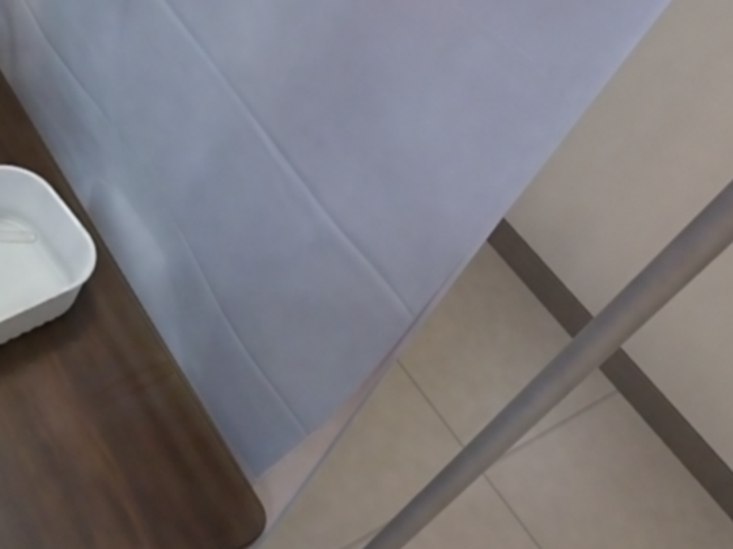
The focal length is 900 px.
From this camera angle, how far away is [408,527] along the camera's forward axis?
74.4 cm

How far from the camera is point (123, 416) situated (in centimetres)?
80.3

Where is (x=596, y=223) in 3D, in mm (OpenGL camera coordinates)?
(508, 117, -2140)

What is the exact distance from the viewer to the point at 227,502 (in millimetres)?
796

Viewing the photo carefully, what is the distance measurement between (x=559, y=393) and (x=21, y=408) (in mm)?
459

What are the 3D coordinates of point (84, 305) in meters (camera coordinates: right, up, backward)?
(-0.279, -0.031, -0.860)

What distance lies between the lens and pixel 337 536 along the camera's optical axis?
5.468ft

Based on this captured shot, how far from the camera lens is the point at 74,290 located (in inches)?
31.65

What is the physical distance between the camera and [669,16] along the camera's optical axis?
1.885 meters

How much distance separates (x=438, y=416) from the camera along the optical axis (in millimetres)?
1941

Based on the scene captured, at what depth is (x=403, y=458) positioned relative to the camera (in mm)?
1836

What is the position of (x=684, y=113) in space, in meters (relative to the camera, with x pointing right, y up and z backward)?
(0.628, 0.327, -1.921)

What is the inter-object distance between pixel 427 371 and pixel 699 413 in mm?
597

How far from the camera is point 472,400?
200.9 cm
